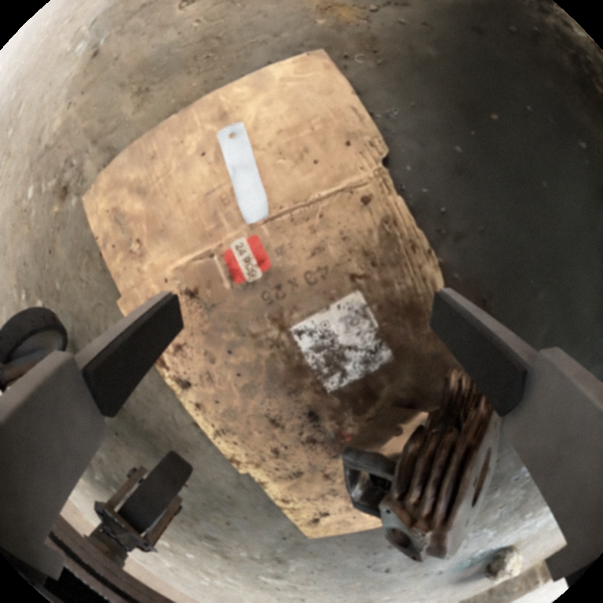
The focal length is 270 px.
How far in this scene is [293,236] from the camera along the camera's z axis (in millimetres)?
271

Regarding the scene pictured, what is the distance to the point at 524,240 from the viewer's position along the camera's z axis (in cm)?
24.0

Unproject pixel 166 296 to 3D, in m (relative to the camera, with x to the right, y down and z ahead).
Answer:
(-0.043, -0.002, 0.078)

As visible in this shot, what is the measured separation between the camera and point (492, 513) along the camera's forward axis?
12.23 inches

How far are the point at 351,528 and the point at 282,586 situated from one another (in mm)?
451

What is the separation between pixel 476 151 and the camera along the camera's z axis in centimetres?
23.3

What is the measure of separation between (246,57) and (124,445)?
2.292 ft

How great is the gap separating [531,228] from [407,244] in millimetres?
170

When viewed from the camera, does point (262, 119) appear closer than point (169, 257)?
Yes

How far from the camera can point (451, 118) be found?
0.233 meters

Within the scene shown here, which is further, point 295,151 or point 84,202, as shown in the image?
point 84,202

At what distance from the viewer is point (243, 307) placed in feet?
0.975

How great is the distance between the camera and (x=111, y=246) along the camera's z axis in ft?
0.980

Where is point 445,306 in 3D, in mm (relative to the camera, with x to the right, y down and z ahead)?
(42, 1, 72)

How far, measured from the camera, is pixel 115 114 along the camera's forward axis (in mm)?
299

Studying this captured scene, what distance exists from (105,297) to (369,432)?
0.416m

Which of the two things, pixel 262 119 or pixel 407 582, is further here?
pixel 407 582
